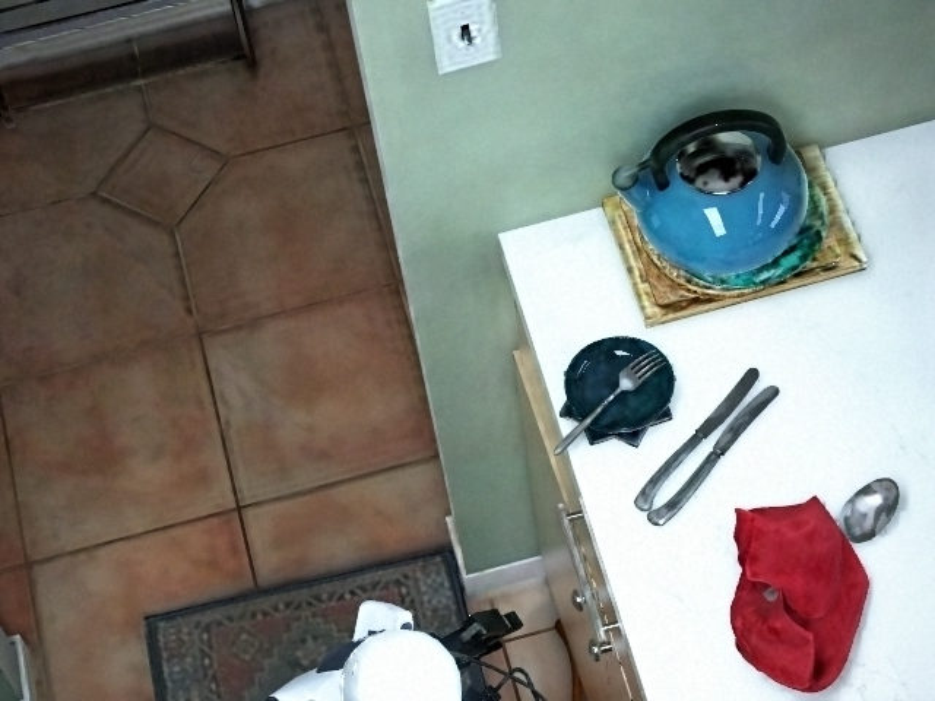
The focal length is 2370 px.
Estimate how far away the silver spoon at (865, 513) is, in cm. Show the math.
Physical size: about 8.3 cm
Opposite edges: (844, 535), (896, 483)
Size in the image = sqrt((896 - 844)^2 + (535 - 483)^2) = 74 px
Distance from the camera = focal length * physical size / size in the image = 2370 * 8.3 / 74 = 265.8 cm
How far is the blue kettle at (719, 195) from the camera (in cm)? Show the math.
Physical size: about 20.3 cm
Opposite edges: (646, 239), (794, 151)
Size in the image = sqrt((794 - 646)^2 + (239 - 151)^2) = 172 px
Distance from the camera = focal length * physical size / size in the image = 2370 * 20.3 / 172 = 279.7 cm
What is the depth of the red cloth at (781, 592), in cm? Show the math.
Physical size: about 14.3 cm
Opposite edges: (735, 591), (866, 596)
Size in the image = sqrt((866 - 735)^2 + (596 - 591)^2) = 131 px
Distance from the camera = focal length * physical size / size in the image = 2370 * 14.3 / 131 = 258.7 cm
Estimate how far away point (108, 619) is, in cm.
373.6
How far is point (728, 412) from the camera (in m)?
2.768
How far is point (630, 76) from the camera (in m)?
2.754
